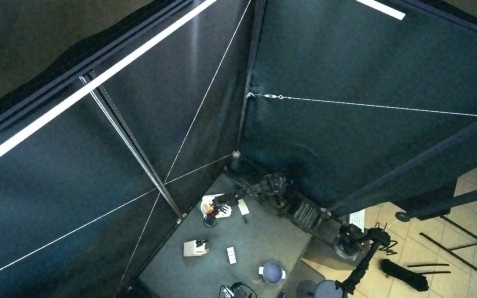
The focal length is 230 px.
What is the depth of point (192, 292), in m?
1.332
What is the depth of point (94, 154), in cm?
54.2
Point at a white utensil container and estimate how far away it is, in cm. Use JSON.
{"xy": [190, 249], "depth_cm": 134.7}
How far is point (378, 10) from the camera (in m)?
0.619
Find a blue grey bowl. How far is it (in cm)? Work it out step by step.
Position in the image: (270, 267)
Edges: (264, 279), (280, 265)
Size in the image = √((280 − 264)² + (279 − 265)²) = 21 px
Physical size ≈ 12.0 cm
Depth = focal length × physical size ÷ size in the image = 230 × 12.0 ÷ 21 = 131.4 cm
